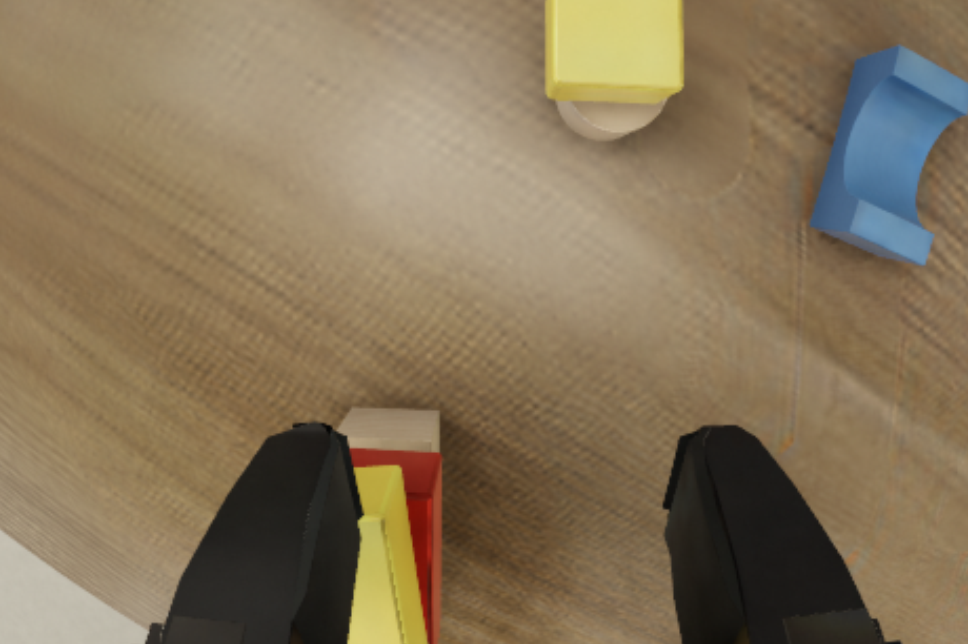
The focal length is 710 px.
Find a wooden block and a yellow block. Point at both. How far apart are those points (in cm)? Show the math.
Wooden block: at (390, 421), depth ≈ 21.5 cm
Yellow block: at (621, 30), depth ≈ 14.8 cm
Gap across the image ≈ 11.3 cm
Depth gap = 21.5 - 14.8 = 6.7 cm
Total distance = √(gap across the image² + depth gap²) = √(11.3² + 6.7²) = 13.1 cm
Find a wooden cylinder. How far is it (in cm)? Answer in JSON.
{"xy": [605, 116], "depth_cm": 17.9}
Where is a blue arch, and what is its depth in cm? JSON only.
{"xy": [912, 110], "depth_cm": 18.7}
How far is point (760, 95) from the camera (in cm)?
20.6
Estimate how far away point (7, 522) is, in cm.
24.3
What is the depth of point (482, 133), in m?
0.210
